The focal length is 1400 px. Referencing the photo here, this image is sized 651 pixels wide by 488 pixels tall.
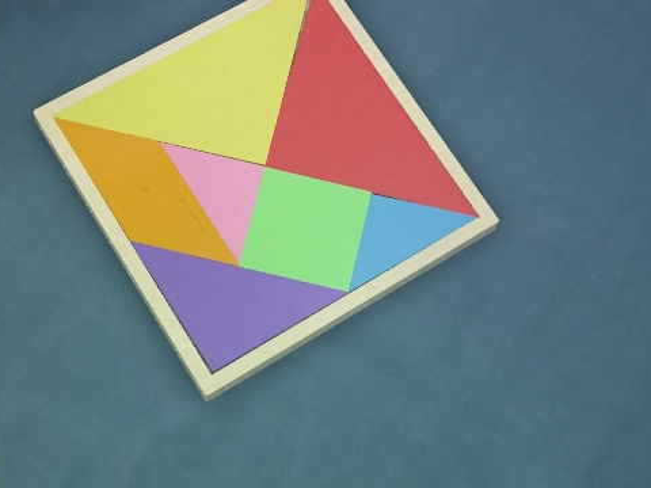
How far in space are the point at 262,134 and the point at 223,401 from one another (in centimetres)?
10.7

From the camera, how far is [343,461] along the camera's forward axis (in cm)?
51.0

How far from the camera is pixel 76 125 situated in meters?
0.544

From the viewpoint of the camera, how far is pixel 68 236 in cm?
53.4

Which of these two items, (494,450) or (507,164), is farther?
(507,164)

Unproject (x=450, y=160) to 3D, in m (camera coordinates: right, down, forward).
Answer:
(0.049, -0.033, 0.551)

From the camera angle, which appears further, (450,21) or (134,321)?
(450,21)

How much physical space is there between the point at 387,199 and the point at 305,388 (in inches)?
3.17

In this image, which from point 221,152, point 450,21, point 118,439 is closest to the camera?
point 118,439

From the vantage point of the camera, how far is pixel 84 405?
510 mm

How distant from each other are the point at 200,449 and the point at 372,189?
0.394 feet

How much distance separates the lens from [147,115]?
0.548m

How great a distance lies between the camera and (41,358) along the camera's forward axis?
1.692 feet

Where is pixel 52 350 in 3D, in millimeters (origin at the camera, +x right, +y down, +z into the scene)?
(-101, 39, 517)

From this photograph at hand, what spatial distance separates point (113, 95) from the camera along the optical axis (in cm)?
55.0

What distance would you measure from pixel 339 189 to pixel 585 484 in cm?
14.4

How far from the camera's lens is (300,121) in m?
0.552
